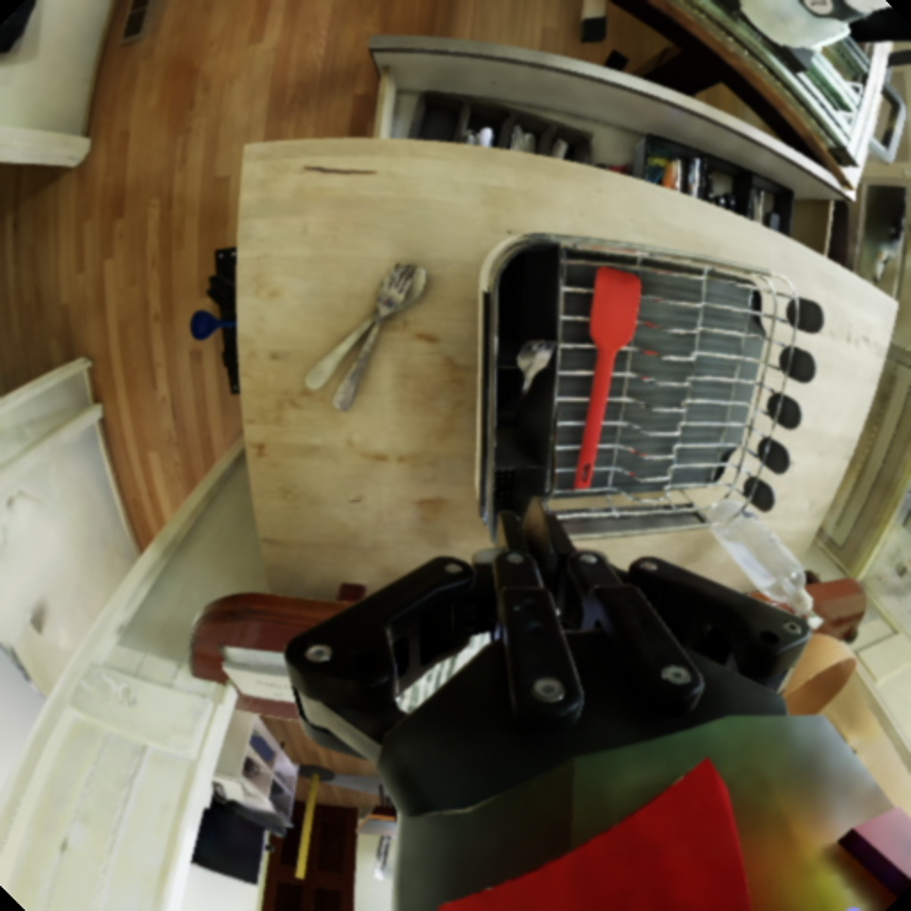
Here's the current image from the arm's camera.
How far does the TCP still need to travel forward to reach the level of the red spatula seen at (614, 330)? I need it in m.
Answer: The axial distance from the jaws to the red spatula seen at (614, 330) is 0.29 meters.
left or right for the silver fork seen at (392, 301)
Answer: Relative to the gripper, the silver fork seen at (392, 301) is on the left.
what correction lines the end effector up with the red spatula seen at (614, 330)? horizontal and vertical
I need it in m.
Answer: The end effector points straight at the red spatula seen at (614, 330) after shifting 0.14 meters right and 0.09 meters up.
